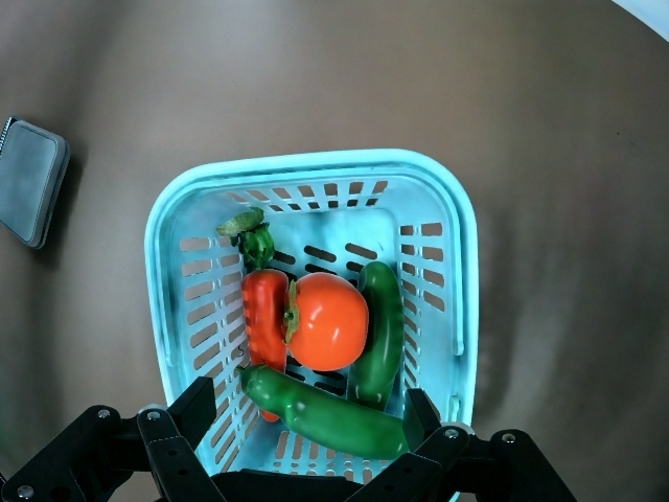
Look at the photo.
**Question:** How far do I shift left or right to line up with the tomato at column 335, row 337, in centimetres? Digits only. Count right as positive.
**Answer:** +1.2

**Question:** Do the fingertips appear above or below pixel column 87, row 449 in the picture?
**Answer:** above

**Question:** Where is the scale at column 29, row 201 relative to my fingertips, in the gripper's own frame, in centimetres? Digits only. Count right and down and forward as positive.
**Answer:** (-37.4, -12.7, +14.9)

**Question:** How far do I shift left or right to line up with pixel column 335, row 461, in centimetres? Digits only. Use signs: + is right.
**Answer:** +1.2

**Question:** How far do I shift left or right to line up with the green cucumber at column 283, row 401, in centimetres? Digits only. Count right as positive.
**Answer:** -3.3

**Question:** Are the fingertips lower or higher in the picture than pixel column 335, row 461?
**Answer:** higher

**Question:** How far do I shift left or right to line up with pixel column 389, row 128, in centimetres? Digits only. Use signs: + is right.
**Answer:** +6.7

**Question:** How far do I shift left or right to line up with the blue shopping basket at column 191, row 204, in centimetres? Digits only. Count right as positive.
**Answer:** -7.8

